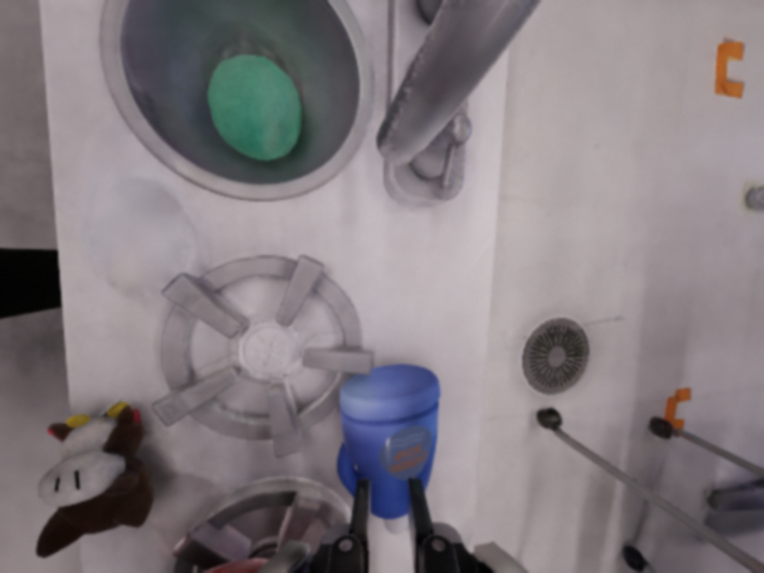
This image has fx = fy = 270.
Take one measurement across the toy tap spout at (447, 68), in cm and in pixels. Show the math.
Physical span ≈ 1.8 cm
Edge pixels: (419, 47), (475, 89)
Span in pixels = √((475 − 419)² + (89 − 47)²) = 70 px
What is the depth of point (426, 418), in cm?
17.8
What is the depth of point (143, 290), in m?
0.18
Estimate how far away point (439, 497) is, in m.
0.24
